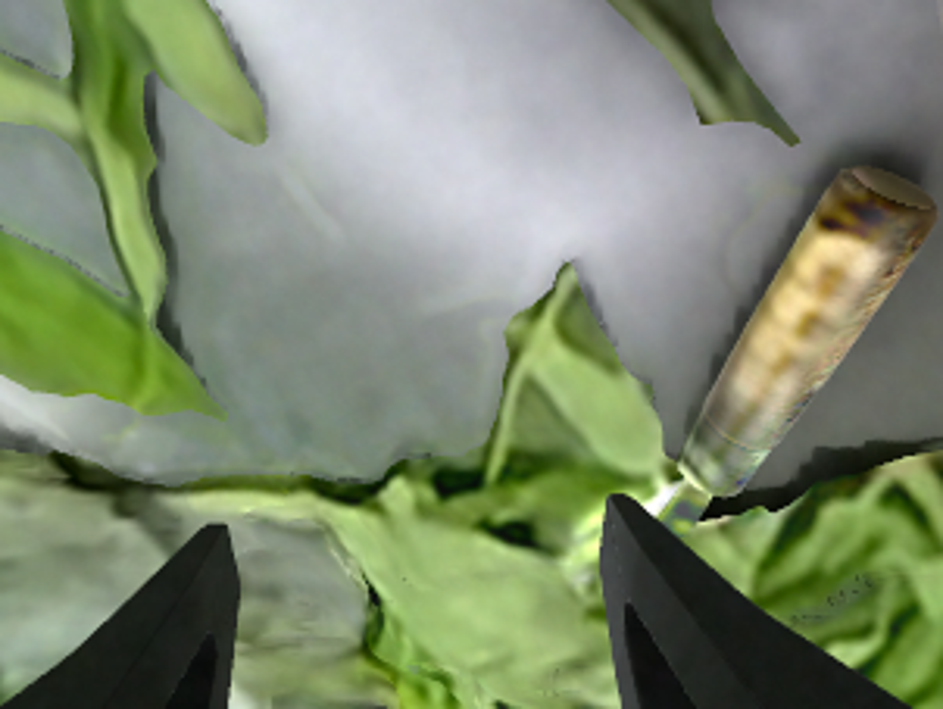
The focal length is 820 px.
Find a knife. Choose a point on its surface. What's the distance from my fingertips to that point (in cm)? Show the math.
Where the fingertips would meet: pixel (418, 540), depth: about 11.9 cm
Knife: pixel (732, 441), depth: about 23.7 cm
Forward = object depth - fingertip depth = 23.7 - 11.9 = 11.8 cm
Right of the fingertips: about 8.8 cm
Down from the fingertips: about -0.3 cm
Total distance = sqrt(forward^2 + right^2 + down^2) = sqrt(11.8^2 + 8.8^2 + (-0.3)^2) = 14.7 cm
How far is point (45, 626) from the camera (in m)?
0.273
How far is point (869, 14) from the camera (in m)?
0.187
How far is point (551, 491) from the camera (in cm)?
27.9
